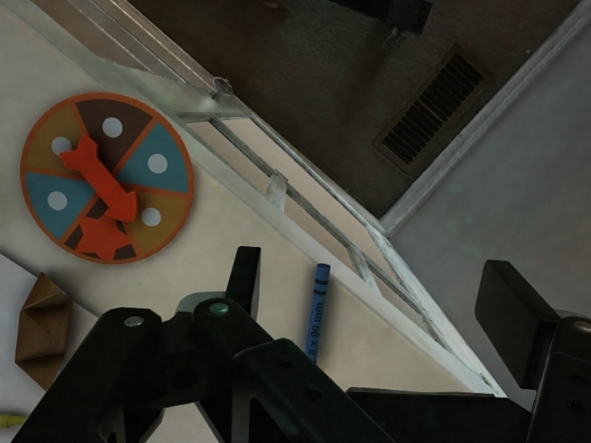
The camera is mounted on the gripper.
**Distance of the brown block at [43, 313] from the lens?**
~28.4 centimeters

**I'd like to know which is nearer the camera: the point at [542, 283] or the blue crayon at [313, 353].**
the blue crayon at [313, 353]

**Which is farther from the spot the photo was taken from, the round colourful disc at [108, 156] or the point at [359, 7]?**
the point at [359, 7]

